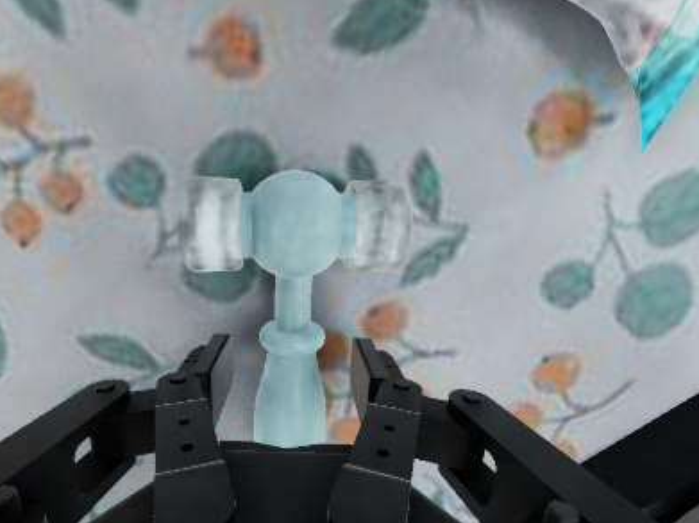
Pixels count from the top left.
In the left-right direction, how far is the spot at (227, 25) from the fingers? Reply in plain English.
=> I need to move sideways to line up with the spot at (227, 25), and the move is 0.9 in to the left.
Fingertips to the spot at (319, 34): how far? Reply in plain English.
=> The spot at (319, 34) is located 4.8 in from the end effector's fingertips.
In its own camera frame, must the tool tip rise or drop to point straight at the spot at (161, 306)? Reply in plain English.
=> Pointing the TCP at the spot at (161, 306) means moving it in the image up.
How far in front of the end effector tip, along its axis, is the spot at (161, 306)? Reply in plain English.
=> Along the gripper's pointing direction, the spot at (161, 306) lies ahead of the fingertips by 0.8 in.
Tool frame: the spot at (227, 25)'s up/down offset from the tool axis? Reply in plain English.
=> Looking through the wrist camera, the vertical separation between the gripper's forward line and the spot at (227, 25) is 4.8 in up.
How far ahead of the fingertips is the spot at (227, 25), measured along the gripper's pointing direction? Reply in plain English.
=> The along-axis distance from the fingertips to the spot at (227, 25) works out to 0.8 in.
